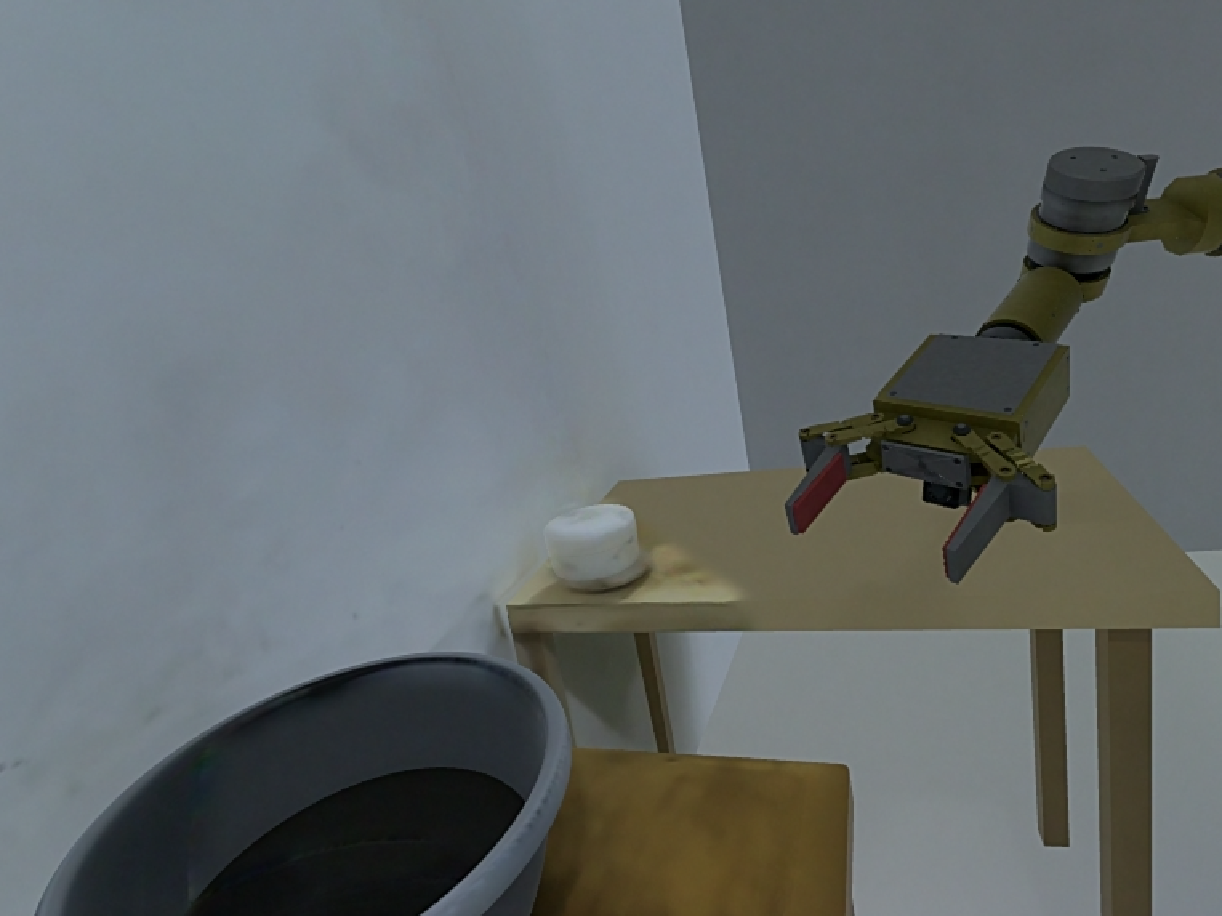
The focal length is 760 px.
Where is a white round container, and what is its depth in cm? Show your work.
Pixel: (570, 551)
Opposite edges: (547, 554), (637, 531)
Span in the image = √((637 - 547)² + (554 - 531)²) = 93 px
True span ≈ 12.9 cm
Depth = focal length × true span / span in the image = 760 × 12.9 / 93 = 105.4 cm
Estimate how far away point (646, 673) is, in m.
1.51
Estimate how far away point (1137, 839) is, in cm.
87.0
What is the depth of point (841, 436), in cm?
48.0
